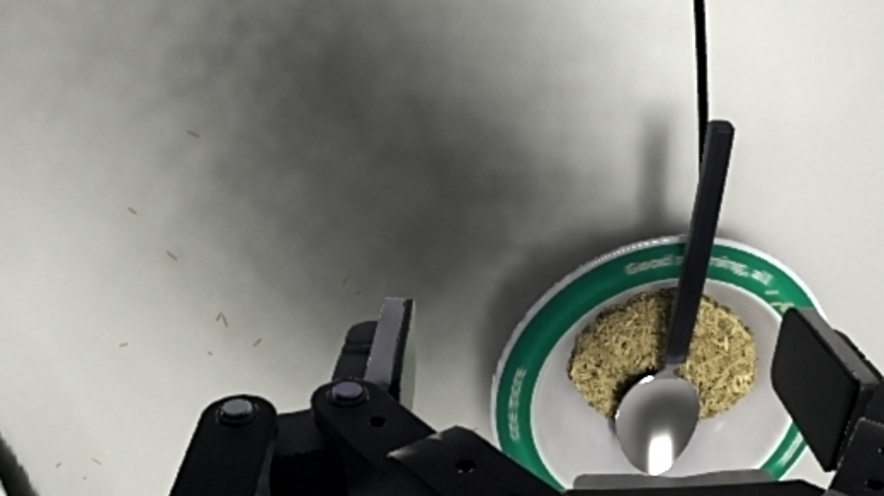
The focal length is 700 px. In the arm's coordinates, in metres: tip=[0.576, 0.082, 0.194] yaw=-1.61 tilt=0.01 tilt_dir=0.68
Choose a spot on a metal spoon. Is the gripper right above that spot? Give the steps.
Metal spoon: at (667, 417)
Going straight down, the gripper lands at: (545, 165)
Error right in the image ≈ 0.069 m
Error up in the image ≈ -0.122 m
Image right, in the arm's axes = (cos(yaw), sin(yaw)) = (cos(-1.61), sin(-1.61)) = (-0.039, -0.999)
Image up, in the arm's axes = (-sin(yaw), cos(yaw)) = (0.999, -0.039)
Move = error right × image right + error up × image up = 0.069 × (-0.039, -0.999) + (-0.122) × (0.999, -0.039) = (-0.125, -0.064) m
Goal = tip + move = (0.576, 0.082) + (-0.125, -0.064) = (0.451, 0.018) m
Length of the move = √((-0.125)² + (-0.064)²) = 0.140 m
Lined up (within 0.02 m)? 0.140 ≥ 0.02, so no
